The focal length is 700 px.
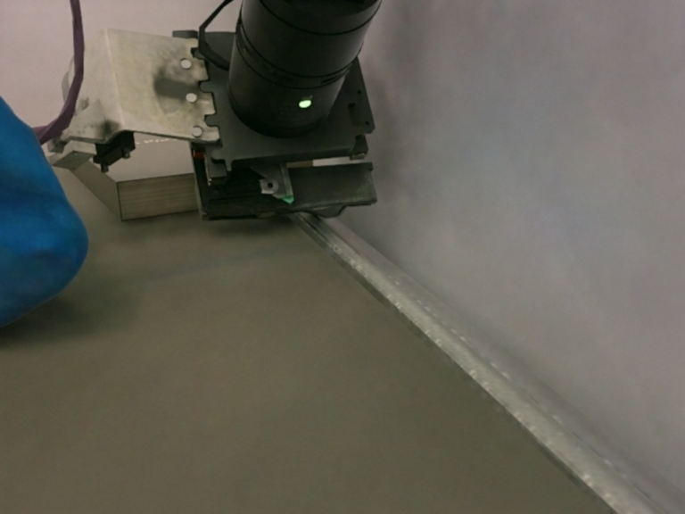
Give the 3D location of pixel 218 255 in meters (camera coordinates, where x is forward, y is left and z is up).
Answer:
(0.349, 0.062, 0.001)

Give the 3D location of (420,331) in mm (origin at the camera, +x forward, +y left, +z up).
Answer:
(283, -31, -30)

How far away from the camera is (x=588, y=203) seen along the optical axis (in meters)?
0.25

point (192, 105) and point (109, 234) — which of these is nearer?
point (192, 105)

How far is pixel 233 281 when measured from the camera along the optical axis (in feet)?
1.03

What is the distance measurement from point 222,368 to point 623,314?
0.454ft

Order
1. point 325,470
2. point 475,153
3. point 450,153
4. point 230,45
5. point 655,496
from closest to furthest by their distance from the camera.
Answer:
point 325,470
point 655,496
point 475,153
point 450,153
point 230,45

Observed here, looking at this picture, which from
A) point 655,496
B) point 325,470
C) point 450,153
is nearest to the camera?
point 325,470

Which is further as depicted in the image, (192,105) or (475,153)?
(192,105)

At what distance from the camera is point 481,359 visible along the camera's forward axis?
0.834 feet

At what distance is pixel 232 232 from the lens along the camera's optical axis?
0.39 metres

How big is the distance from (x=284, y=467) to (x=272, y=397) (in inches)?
1.43

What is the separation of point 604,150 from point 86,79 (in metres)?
0.25

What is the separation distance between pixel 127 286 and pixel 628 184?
208 millimetres

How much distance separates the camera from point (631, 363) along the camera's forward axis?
9.50 inches

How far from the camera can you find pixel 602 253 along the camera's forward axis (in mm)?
249

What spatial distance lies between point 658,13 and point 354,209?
30.6cm

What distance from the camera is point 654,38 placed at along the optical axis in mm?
215

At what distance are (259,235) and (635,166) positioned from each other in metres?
0.21

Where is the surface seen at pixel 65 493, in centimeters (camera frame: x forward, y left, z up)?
(17.3, 6.8, -5.8)

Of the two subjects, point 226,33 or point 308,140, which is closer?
point 308,140

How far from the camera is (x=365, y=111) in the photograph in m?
0.39

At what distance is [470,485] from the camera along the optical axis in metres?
0.17
